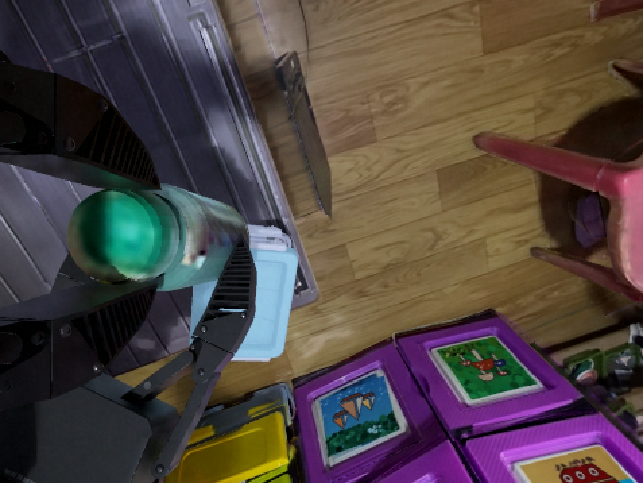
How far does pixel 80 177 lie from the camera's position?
0.487ft

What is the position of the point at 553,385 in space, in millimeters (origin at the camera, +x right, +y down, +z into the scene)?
(579, 359, 1034)

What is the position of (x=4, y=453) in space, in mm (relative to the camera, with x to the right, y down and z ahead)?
(-143, 96, 186)

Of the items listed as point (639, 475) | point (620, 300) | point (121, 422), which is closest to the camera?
point (121, 422)

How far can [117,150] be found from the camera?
14.3 centimetres

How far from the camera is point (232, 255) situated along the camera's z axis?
0.765 ft

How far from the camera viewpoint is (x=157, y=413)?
21.1 cm

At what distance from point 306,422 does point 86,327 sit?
44.01 inches

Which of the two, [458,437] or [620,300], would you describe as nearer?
[458,437]

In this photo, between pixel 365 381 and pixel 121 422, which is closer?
pixel 121 422

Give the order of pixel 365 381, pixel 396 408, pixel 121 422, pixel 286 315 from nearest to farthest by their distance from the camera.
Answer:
pixel 121 422 → pixel 286 315 → pixel 396 408 → pixel 365 381

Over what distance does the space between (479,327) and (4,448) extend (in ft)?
4.166

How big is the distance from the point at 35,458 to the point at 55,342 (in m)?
0.114

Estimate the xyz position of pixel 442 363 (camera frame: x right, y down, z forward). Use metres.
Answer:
(0.342, 0.344, 1.167)

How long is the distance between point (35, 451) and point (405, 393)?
1019mm

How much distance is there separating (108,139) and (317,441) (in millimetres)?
1089

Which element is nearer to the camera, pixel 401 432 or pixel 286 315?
pixel 286 315

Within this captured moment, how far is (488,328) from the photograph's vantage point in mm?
1280

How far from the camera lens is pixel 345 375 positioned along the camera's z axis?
123.6 centimetres

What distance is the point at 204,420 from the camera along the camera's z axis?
1238mm

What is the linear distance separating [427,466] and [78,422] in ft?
2.760

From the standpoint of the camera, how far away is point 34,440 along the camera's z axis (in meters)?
0.189

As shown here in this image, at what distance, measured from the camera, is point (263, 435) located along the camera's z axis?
103.3 centimetres
